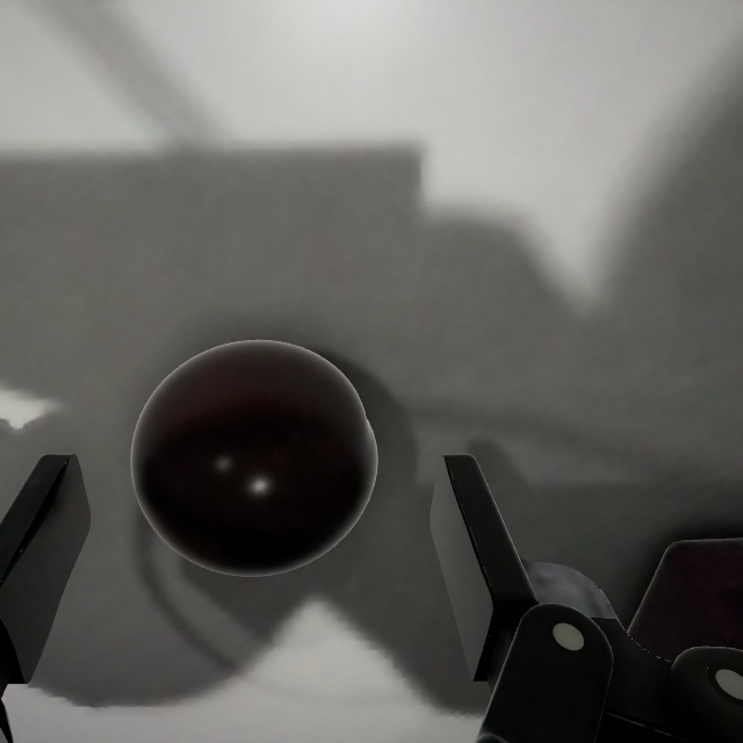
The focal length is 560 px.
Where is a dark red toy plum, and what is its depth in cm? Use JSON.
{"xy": [298, 432], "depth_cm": 10.3}
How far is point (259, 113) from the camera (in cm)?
11.4
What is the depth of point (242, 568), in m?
0.11
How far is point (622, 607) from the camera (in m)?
0.20
